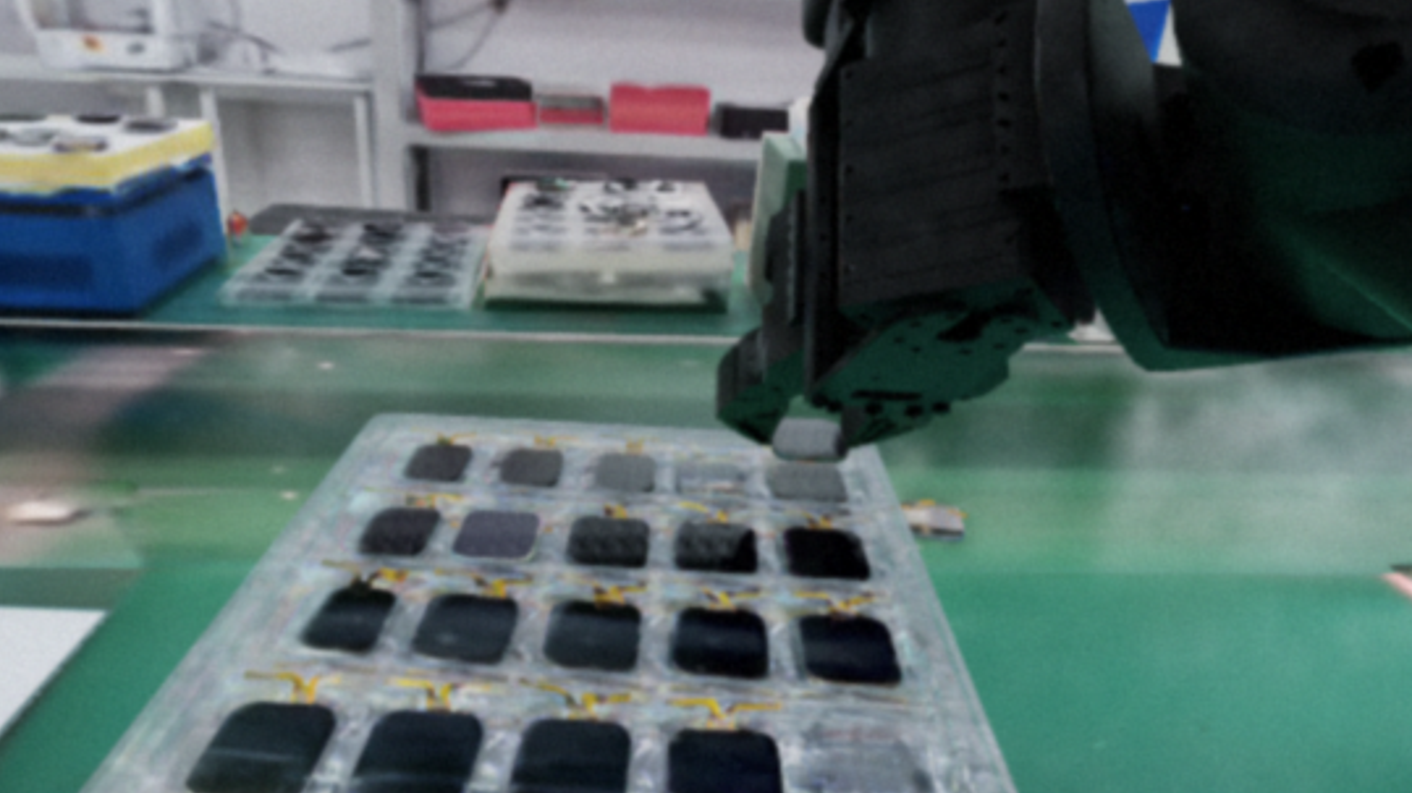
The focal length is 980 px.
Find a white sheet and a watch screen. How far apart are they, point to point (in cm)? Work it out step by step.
White sheet: at (1, 658), depth ~ 43.7 cm
Watch screen: at (808, 440), depth ~ 47.8 cm
Difference across the image ~ 37.8 cm
Depth difference = 47.8 - 43.7 = 4.1 cm
Total distance = sqrt(difference across the image**2 + depth difference**2) = sqrt(37.8**2 + 4.1**2) = 38.0 cm
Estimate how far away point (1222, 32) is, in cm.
15.8
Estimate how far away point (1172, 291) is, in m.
0.250
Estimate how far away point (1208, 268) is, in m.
0.254
